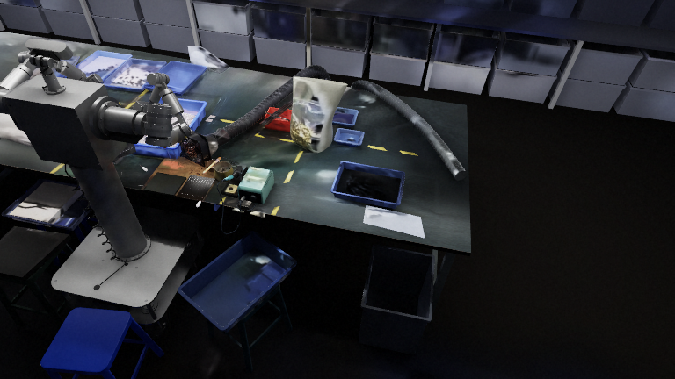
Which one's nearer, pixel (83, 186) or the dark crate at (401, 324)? Pixel (83, 186)
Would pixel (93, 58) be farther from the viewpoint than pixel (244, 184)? Yes
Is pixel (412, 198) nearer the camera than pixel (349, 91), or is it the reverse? Pixel (412, 198)
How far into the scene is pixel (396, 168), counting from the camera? 2.24 meters
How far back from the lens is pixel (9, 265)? 1.97 meters
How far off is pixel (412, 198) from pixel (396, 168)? 0.24 meters
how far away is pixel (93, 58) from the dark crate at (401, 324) 2.73 meters
